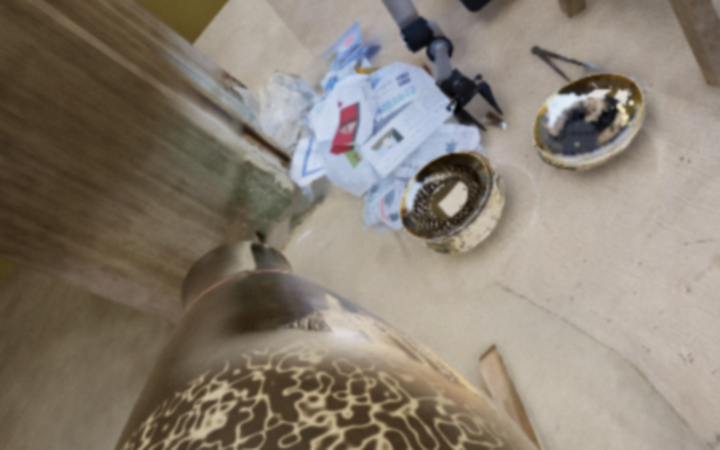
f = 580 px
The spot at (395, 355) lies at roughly seventy-two centimetres from the camera.
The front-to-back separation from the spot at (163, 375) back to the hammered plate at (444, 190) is thirty-nine centimetres.
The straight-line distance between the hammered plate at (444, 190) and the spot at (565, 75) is thirty-six centimetres.
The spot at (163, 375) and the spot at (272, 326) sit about sixteen centimetres from each other.
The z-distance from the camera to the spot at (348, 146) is one hundred fifty-three centimetres.
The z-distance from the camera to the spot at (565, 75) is one hundred twenty-one centimetres.
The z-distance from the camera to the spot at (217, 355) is seventy-five centimetres.
